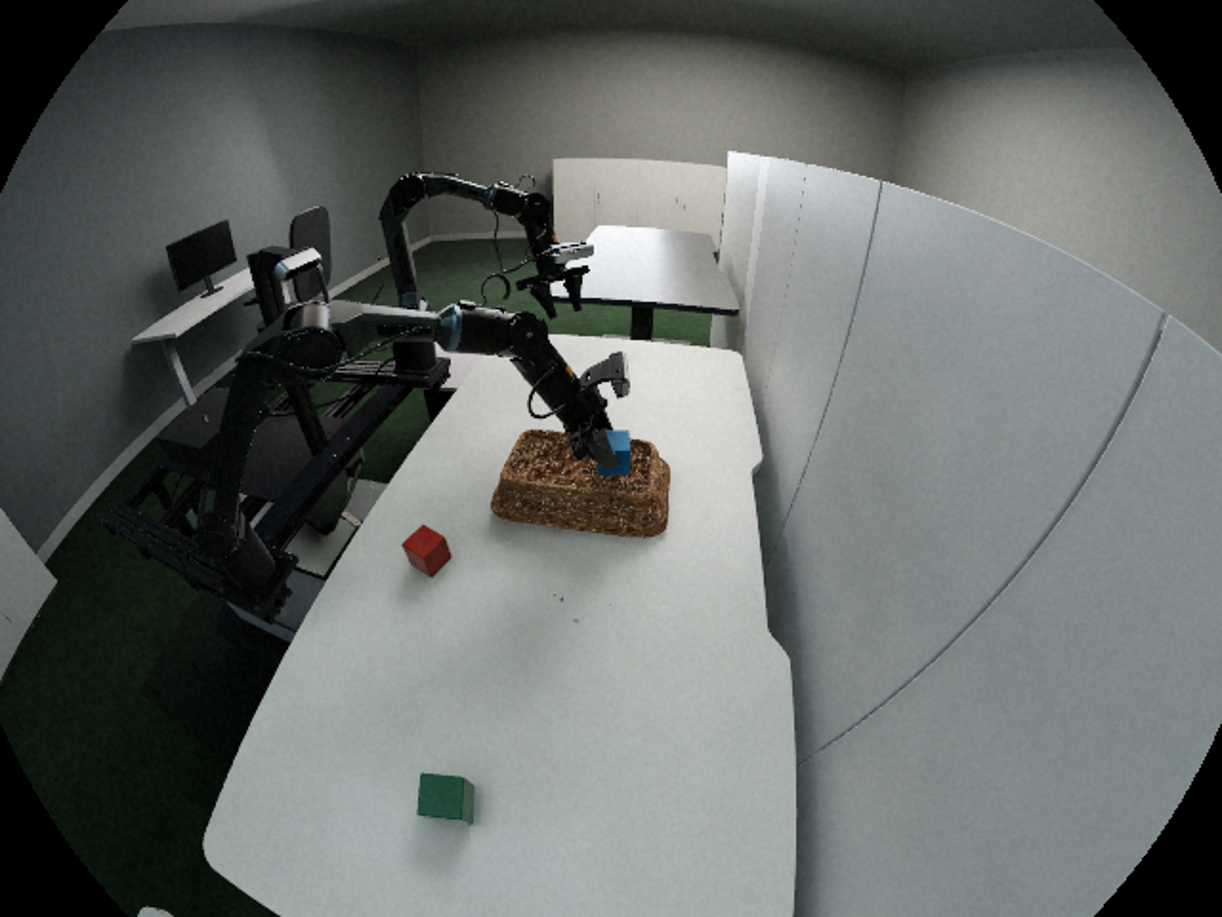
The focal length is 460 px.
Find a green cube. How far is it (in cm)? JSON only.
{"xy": [453, 809], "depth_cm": 34.9}
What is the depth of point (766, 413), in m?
1.015
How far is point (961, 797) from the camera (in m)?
0.188
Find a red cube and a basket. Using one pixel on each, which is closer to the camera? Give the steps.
Red cube: at (436, 553), depth ~ 62.8 cm
Basket: at (548, 447), depth ~ 78.8 cm
Depths: 62.8 < 78.8
Closer: red cube
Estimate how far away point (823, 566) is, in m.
0.561
